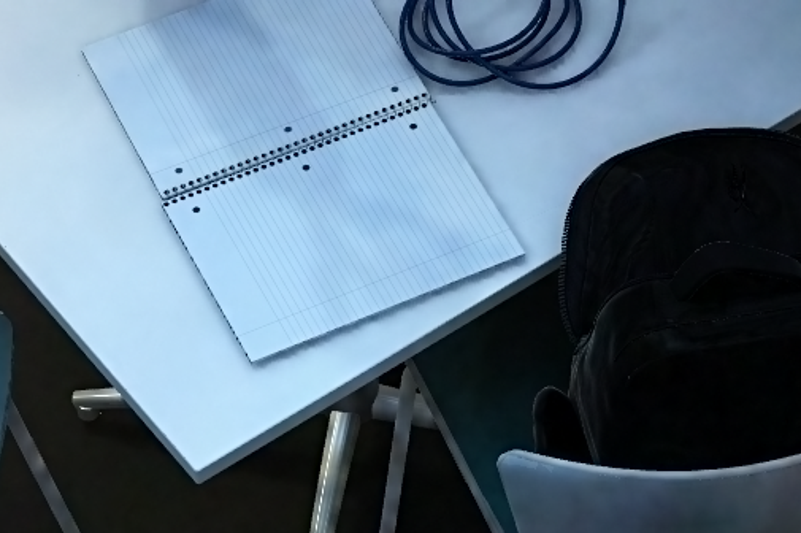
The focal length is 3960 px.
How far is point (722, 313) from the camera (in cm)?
326.9
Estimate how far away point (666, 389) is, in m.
3.30
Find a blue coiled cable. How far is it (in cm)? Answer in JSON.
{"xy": [473, 54], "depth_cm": 364.4}
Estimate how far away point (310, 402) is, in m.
3.46
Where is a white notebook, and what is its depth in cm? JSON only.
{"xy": [360, 115], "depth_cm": 363.9}
